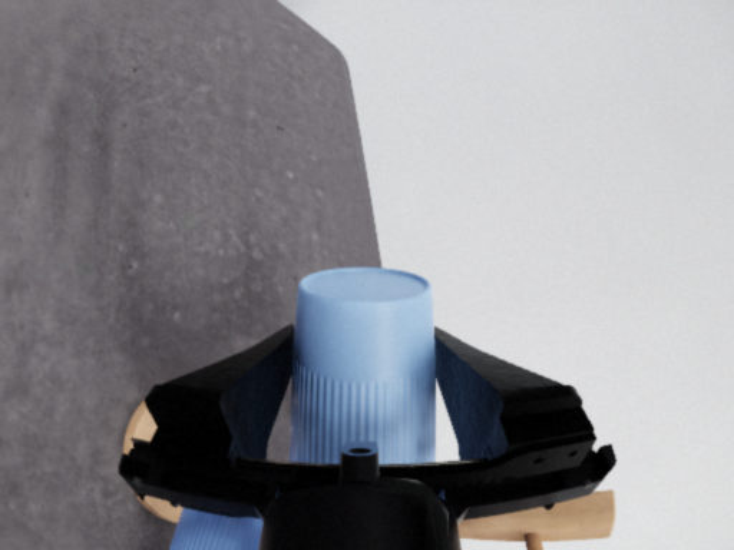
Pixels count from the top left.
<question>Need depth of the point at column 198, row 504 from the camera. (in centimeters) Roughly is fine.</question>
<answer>9</answer>
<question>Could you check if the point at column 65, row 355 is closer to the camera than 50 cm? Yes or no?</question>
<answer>yes</answer>
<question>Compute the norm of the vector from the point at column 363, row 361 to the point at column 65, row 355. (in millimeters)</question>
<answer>267</answer>
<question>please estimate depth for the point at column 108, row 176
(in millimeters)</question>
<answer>270</answer>
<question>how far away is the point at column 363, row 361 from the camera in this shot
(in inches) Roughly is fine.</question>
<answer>5</answer>
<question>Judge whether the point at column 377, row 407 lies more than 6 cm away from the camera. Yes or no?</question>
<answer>yes</answer>
